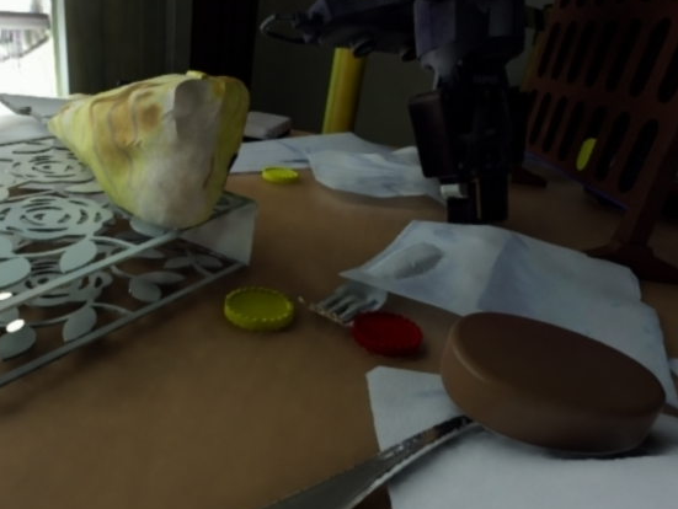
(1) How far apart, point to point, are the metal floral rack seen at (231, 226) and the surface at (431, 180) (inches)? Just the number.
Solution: 10.5
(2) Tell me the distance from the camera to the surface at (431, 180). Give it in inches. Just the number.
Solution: 19.6
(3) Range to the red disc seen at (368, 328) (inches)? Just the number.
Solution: 9.5
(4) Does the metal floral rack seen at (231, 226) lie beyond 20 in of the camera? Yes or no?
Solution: no
